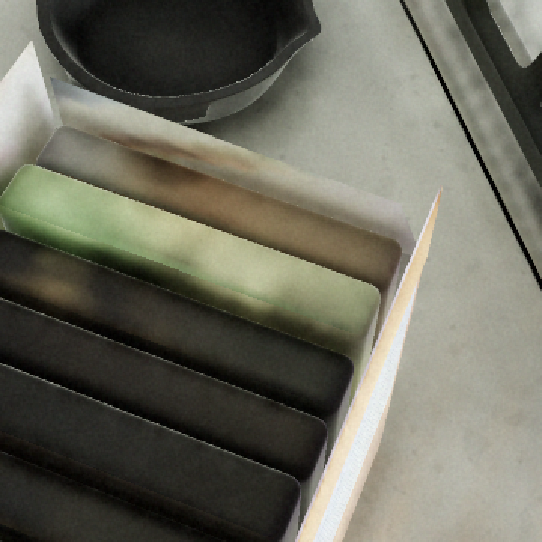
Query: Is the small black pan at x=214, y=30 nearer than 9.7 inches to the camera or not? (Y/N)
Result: N
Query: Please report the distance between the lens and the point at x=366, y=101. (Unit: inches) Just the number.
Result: 15.5
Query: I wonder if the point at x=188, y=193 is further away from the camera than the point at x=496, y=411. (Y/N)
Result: N
